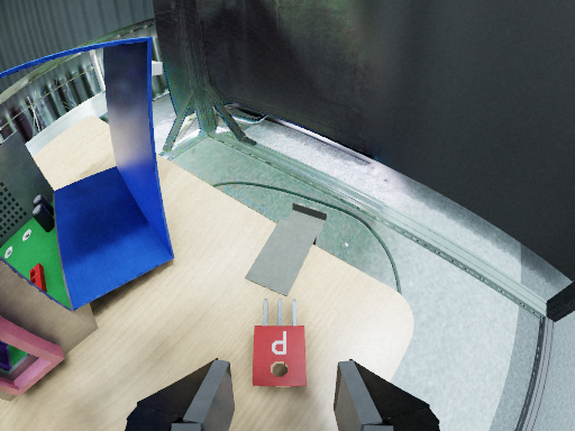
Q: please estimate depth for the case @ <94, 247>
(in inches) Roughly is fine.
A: 5 inches.
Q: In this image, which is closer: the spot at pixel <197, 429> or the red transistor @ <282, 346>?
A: The spot at pixel <197, 429>.
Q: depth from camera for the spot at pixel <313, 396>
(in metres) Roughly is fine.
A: 0.10 metres.
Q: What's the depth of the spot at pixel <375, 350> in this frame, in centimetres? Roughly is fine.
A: 12 centimetres.
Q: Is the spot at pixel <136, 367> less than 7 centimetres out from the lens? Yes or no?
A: No.
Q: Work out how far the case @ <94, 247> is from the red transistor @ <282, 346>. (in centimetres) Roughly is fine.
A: 14 centimetres.
